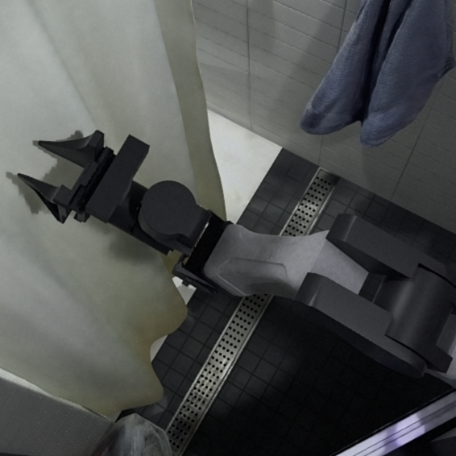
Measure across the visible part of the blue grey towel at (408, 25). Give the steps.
Real span ≈ 18.4 cm
Opposite edges: (360, 2), (452, 46)
Apparent span = √((452 − 360)² + (46 − 2)²) = 102 px
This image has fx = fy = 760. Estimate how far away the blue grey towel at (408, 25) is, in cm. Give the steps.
Depth = focal length × real span / apparent span = 760 × 18.4 / 102 = 137.1 cm
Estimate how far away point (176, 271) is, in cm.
85.3
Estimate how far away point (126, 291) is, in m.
1.629
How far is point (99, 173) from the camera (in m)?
0.839
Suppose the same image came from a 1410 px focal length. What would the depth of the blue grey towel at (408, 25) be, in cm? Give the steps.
Depth = focal length × real span / apparent span = 1410 × 18.4 / 102 = 254.4 cm
